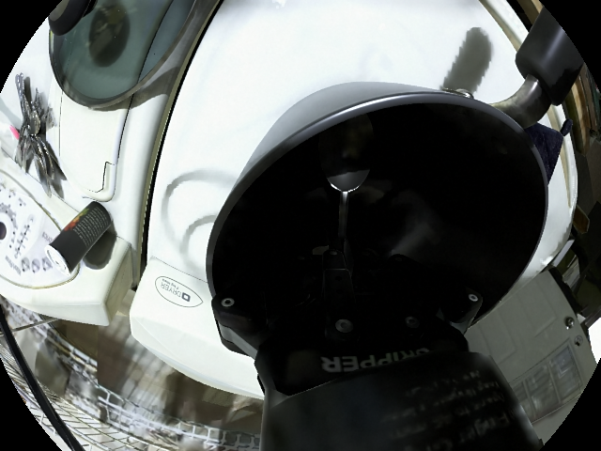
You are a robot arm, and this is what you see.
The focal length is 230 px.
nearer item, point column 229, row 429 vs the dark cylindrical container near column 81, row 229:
The dark cylindrical container near column 81, row 229.
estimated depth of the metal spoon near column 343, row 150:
14.5 centimetres.
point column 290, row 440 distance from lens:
3.0 centimetres.
